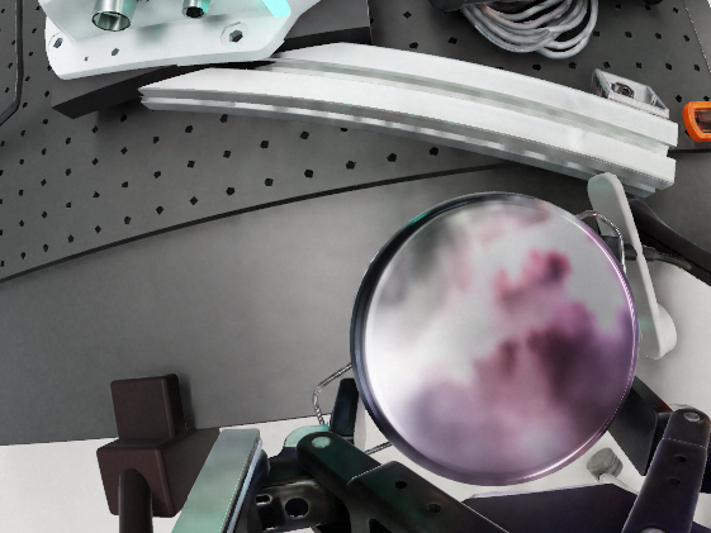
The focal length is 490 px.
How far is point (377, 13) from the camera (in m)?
0.274
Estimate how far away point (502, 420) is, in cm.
13.1
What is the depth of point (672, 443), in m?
0.094
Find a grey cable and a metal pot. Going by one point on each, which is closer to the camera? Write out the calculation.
Grey cable: pixel (527, 42), depth ~ 25.6 cm
Metal pot: pixel (518, 305), depth ~ 12.9 cm
Depths: 12.9 < 25.6
Closer to the camera: metal pot
